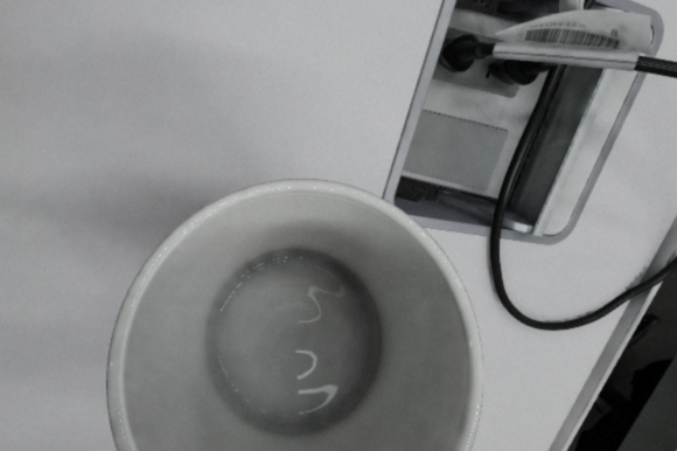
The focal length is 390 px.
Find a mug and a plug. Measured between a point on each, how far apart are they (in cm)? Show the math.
Mug: pixel (325, 423), depth ≈ 15.7 cm
Plug: pixel (455, 60), depth ≈ 24.7 cm
Difference across the image ≈ 19.9 cm
Depth difference = 24.7 − 15.7 = 9.0 cm
Distance = √(difference across the image² + depth difference²) = √(19.9² + 9.0²) = 21.8 cm
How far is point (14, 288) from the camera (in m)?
0.211
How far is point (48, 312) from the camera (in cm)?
22.0
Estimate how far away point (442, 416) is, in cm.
9.2
